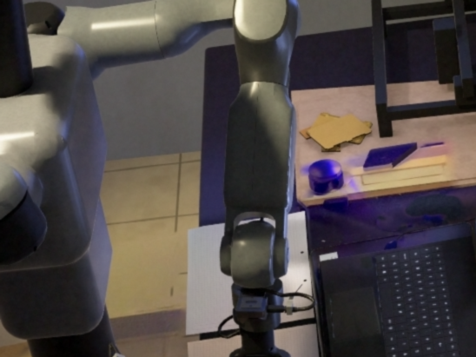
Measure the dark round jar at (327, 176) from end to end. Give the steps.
Real span ≈ 6.2 cm
Opposite edges: (308, 176), (343, 176)
Span in pixels = 343 − 308 = 35 px
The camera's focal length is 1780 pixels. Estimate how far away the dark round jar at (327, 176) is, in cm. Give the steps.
Depth = focal length × real span ÷ span in pixels = 1780 × 6.2 ÷ 35 = 315.3 cm
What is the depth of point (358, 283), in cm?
292.3
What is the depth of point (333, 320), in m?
2.860
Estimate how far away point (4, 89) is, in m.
2.419
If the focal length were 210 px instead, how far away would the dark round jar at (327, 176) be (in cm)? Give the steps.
Depth = focal length × real span ÷ span in pixels = 210 × 6.2 ÷ 35 = 37.2 cm
